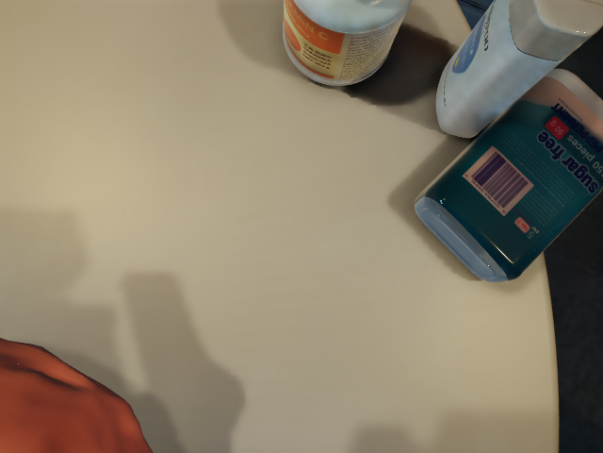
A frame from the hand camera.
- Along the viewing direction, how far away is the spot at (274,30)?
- around 29.7 cm
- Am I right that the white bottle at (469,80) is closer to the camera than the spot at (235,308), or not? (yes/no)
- yes
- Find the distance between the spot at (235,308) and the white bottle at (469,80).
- around 15.0 cm
